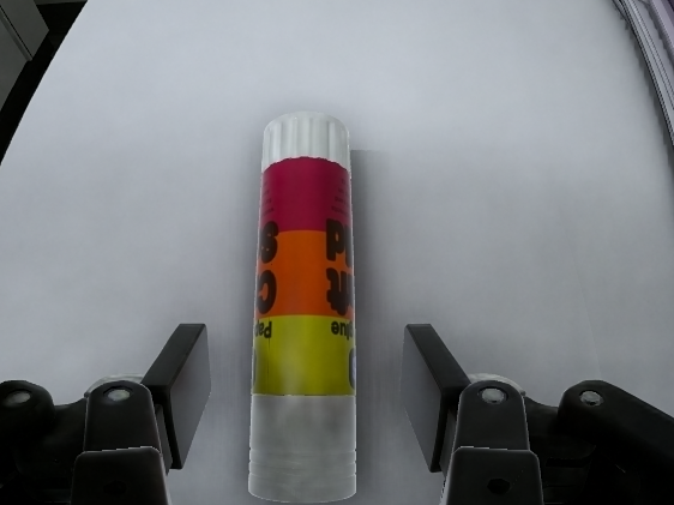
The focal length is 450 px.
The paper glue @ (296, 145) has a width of 1.1 inches.
